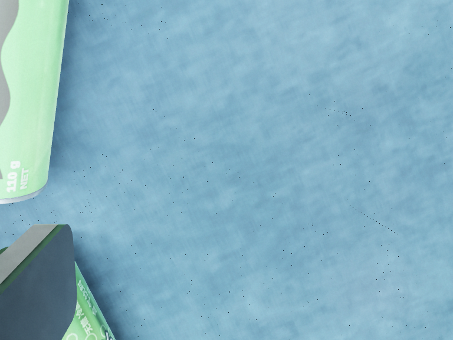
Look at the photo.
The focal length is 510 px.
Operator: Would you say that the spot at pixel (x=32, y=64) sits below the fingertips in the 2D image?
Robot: No.
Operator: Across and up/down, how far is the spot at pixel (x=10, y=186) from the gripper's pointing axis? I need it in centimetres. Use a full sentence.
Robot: To line the gripper up with the spot at pixel (x=10, y=186) in its own frame, it should move 12.1 centimetres left and 2.3 centimetres down.
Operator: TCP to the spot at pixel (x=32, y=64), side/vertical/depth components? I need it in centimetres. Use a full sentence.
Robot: To bring the fingertips to the spot at pixel (x=32, y=64), the gripper must move 10.3 centimetres left, 4.0 centimetres up and 14.0 centimetres forward.
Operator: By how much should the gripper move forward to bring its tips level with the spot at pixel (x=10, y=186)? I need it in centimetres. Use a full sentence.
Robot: Depth-wise, along the approach, the spot at pixel (x=10, y=186) lies in front of the fingers by 14.3 centimetres.
